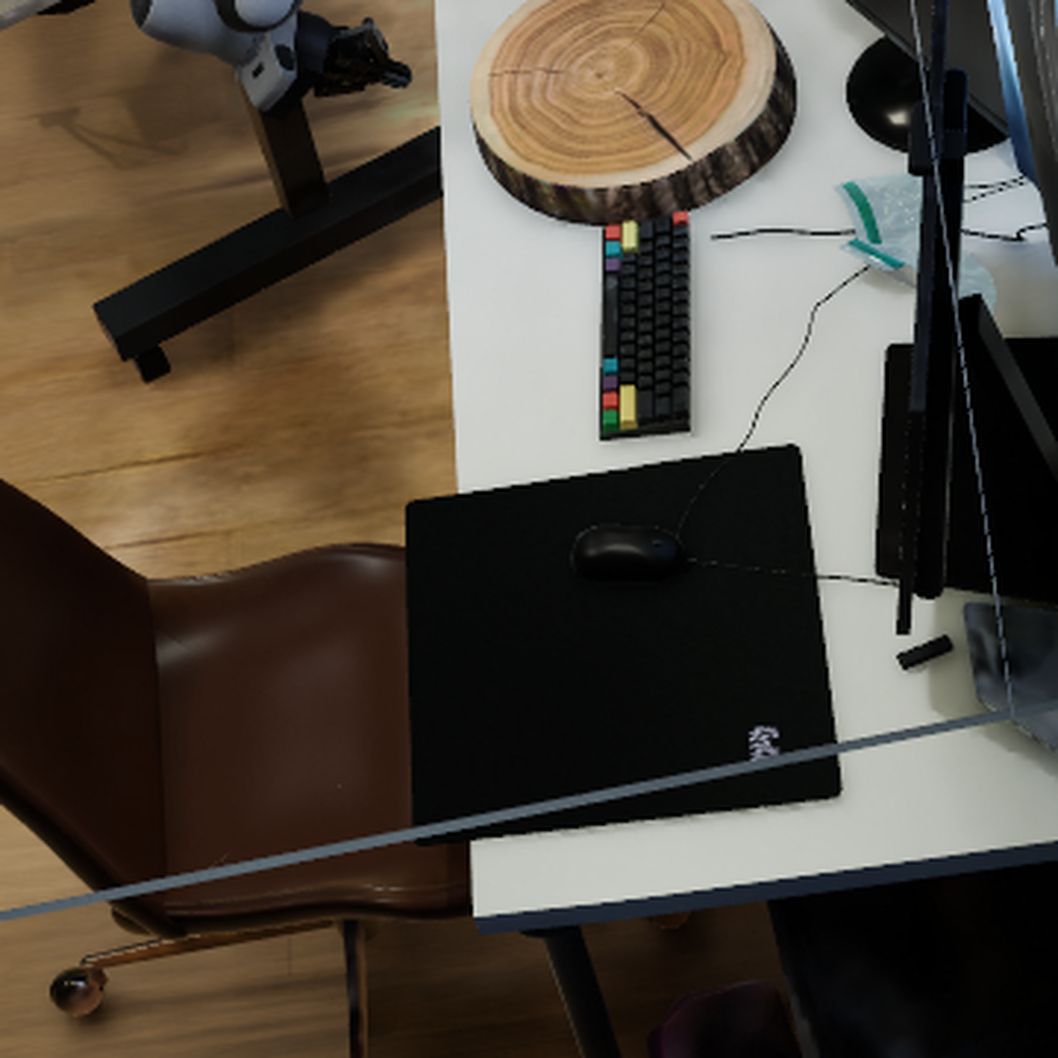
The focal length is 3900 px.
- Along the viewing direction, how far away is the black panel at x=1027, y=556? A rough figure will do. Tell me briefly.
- Maybe 3.9 m.
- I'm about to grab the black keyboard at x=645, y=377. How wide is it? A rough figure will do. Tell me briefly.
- Roughly 0.1 m.
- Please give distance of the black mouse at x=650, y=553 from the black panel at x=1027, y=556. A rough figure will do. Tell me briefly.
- Approximately 0.4 m.
